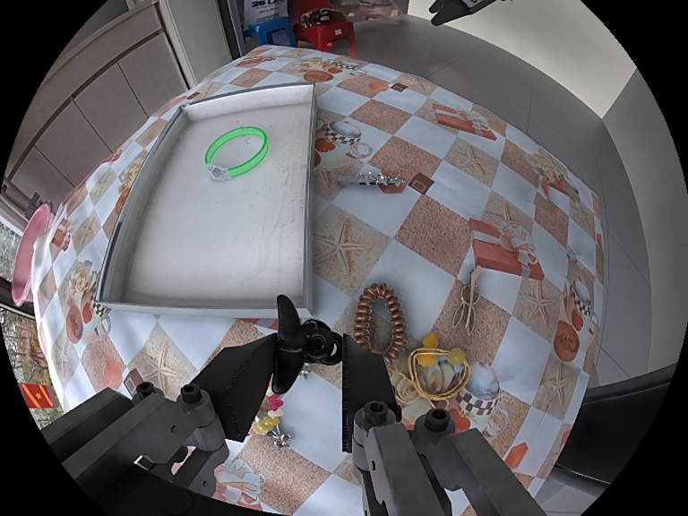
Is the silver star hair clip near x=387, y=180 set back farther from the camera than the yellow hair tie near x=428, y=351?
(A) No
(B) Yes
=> (B) Yes
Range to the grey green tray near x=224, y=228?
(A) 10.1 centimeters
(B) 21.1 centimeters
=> (B) 21.1 centimeters
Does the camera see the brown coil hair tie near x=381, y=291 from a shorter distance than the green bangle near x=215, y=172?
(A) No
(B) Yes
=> (B) Yes
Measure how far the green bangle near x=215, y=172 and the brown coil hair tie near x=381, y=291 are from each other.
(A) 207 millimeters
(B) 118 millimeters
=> (A) 207 millimeters
